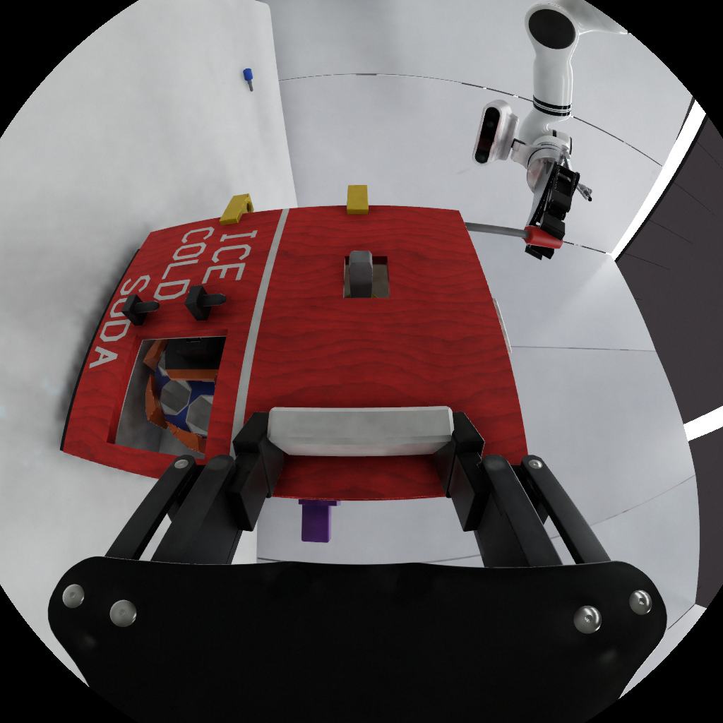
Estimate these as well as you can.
Q: Is the red-handled rod at column 541, row 240 further away from the camera than the dark grey block at column 359, row 287?
[A] Yes [B] No
A: A
Q: What is the depth value of the door at column 431, row 344?
[A] 68.5 centimetres [B] 11.0 centimetres [C] 37.2 centimetres [D] 20.2 centimetres
A: B
Q: From where this photo was taken, how far away is the point at column 54, row 471?
[A] 1.4 centimetres [B] 8.8 centimetres [C] 2.6 centimetres [D] 4.8 centimetres
A: B
Q: So how far away from us is the point at column 77, row 208 in this picture?
[A] 15.5 centimetres [B] 6.0 centimetres [C] 9.7 centimetres
A: C
Q: Estimate how far from the lens the point at column 259, row 337 is.
[A] 11.1 centimetres [B] 6.6 centimetres
A: A
